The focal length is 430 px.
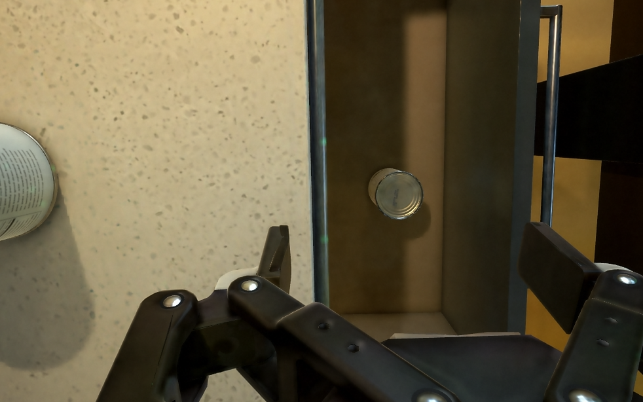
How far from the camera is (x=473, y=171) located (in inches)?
24.34

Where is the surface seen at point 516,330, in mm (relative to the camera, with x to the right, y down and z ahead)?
(236, 156, 514)

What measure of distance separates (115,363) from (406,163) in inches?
28.14

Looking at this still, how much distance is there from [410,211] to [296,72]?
438mm

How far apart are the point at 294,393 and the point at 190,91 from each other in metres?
0.222

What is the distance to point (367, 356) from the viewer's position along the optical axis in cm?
8.1

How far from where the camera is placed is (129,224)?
282 mm

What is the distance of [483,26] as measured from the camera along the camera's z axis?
1.875 ft

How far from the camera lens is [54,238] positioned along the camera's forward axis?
28.3 cm

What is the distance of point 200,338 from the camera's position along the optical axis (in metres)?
0.106

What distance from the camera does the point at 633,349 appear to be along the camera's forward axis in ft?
0.268

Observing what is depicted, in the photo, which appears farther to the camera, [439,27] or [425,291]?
[425,291]

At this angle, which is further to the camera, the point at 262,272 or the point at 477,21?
the point at 477,21

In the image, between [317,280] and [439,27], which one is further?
[439,27]

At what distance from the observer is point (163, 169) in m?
0.277

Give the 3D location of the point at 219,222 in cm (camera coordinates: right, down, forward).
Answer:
(-6.7, 1.4, 28.2)

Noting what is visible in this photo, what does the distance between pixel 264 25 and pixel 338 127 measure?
0.498m

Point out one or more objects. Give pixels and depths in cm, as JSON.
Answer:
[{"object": "drawer", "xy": [319, 175], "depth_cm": 35.3}, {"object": "food can", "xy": [395, 203], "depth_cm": 66.7}]
